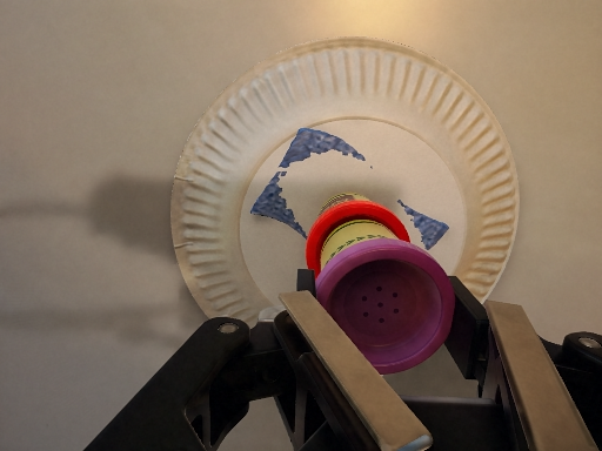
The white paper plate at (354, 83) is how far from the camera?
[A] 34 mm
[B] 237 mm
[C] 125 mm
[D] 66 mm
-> [B] 237 mm
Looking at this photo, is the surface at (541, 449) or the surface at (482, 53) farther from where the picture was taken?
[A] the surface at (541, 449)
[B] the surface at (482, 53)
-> [B] the surface at (482, 53)
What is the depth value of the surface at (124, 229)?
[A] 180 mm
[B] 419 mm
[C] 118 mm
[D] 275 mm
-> [D] 275 mm
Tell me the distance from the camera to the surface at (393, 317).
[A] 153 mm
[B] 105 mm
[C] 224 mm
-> [A] 153 mm
